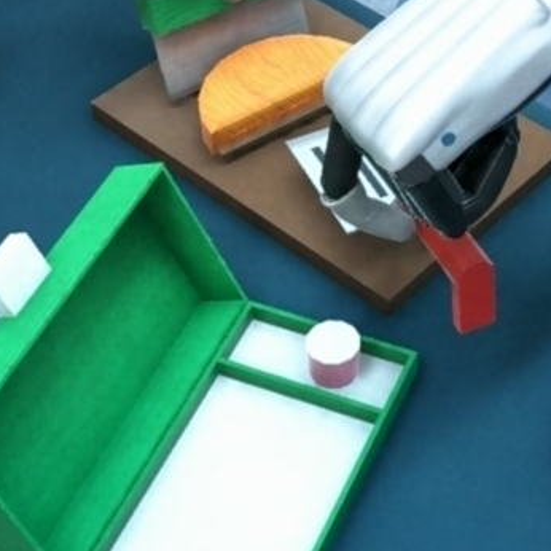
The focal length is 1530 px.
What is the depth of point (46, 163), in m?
0.87
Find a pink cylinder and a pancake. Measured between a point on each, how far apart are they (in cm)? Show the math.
Pink cylinder: at (333, 371), depth ≈ 74.1 cm
Pancake: at (266, 99), depth ≈ 85.3 cm
Difference across the image ≈ 14.2 cm
Depth difference = 85.3 − 74.1 = 11.2 cm
Straight-line distance = √(difference across the image² + depth difference²) = √(14.2² + 11.2²) = 18.1 cm
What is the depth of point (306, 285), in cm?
80.6
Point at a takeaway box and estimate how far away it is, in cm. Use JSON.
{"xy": [105, 314], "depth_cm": 72.7}
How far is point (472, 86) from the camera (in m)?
0.62
